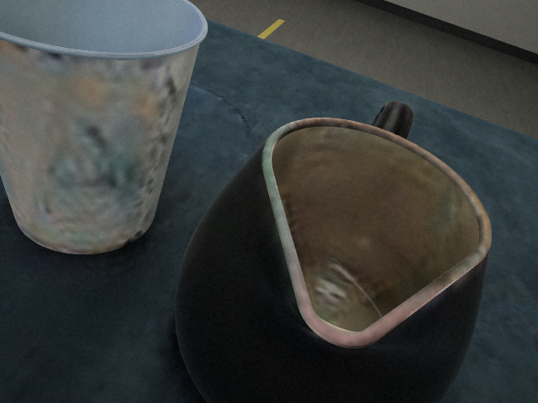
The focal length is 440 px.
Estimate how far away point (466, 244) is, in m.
0.124
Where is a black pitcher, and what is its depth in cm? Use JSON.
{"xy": [362, 210], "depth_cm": 16.6}
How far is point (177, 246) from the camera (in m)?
0.173
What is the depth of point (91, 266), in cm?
15.6
